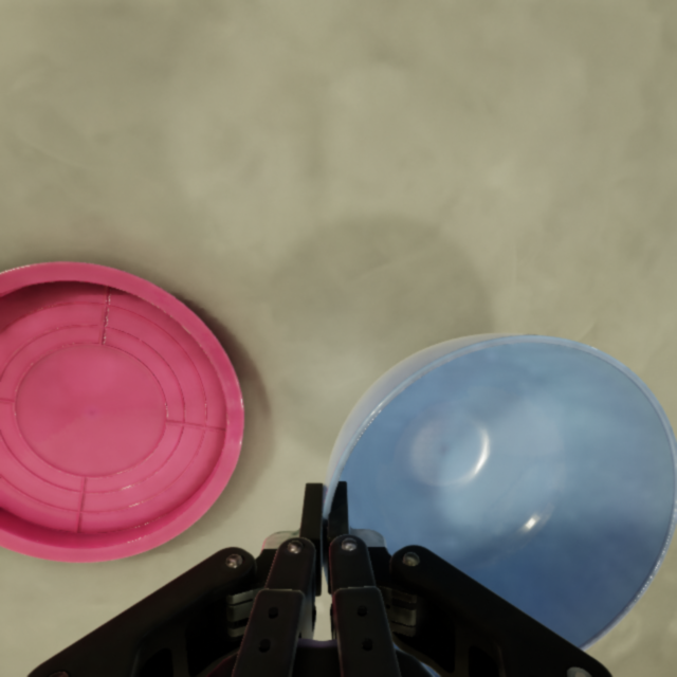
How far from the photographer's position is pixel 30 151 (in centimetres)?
22.9

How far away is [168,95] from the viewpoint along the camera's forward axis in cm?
23.4

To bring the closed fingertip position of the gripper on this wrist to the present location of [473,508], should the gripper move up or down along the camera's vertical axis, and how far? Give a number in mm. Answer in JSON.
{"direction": "down", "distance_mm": 25}

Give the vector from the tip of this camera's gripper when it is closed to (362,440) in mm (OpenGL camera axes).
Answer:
(16, 18, -35)

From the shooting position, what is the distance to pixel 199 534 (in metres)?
0.29

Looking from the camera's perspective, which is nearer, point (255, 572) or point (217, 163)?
point (255, 572)

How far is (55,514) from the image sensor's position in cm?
26.6

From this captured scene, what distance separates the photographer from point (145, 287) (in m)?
0.23

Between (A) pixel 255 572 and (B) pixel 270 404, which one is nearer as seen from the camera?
(A) pixel 255 572

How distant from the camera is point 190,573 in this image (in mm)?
124

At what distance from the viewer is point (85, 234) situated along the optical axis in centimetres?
24.1

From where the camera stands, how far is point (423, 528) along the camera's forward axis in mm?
234

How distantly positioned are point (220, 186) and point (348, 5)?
121mm

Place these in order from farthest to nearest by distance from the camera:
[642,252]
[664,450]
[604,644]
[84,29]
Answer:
1. [604,644]
2. [642,252]
3. [84,29]
4. [664,450]

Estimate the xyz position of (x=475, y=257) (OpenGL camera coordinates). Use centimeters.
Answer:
(8.7, 5.2, -28.0)

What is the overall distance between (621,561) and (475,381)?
10.0cm

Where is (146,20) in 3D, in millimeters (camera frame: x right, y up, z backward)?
(-99, 164, -226)

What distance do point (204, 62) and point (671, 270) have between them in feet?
1.07

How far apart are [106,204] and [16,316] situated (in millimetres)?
79

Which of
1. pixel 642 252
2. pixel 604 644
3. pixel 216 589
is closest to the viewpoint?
pixel 216 589

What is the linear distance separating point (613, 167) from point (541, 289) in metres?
0.09

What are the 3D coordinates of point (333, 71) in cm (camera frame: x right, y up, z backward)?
(-0.3, 14.9, -24.5)

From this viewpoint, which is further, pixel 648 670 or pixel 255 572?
pixel 648 670

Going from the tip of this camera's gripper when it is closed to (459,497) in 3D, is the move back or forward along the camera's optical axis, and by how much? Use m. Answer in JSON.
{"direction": "forward", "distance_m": 0.060}

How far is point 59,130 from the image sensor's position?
22.9cm

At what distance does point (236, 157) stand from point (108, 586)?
0.28 meters

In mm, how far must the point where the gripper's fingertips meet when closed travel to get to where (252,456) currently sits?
113
